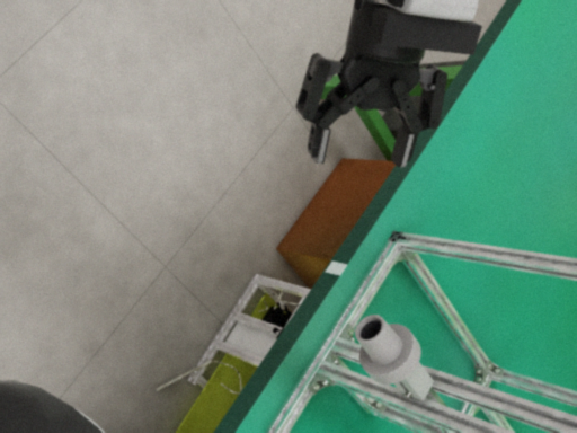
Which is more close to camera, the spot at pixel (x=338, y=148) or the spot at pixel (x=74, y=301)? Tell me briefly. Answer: That's the spot at pixel (x=74, y=301).
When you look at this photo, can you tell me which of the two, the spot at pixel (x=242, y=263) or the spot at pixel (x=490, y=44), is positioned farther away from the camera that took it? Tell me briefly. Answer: The spot at pixel (x=242, y=263) is further away.
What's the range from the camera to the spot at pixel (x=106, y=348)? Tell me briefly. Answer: Somewhere near 1.61 meters.
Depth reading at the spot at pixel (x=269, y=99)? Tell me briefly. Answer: Roughly 1.86 meters.
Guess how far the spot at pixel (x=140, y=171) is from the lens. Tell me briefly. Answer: Approximately 1.62 meters.
